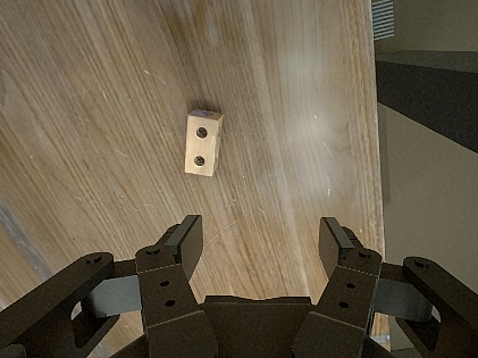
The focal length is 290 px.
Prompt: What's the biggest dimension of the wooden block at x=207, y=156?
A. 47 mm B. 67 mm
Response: B

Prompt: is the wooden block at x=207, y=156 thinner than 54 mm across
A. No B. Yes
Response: B

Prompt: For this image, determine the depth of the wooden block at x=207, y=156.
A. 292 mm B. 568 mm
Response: A

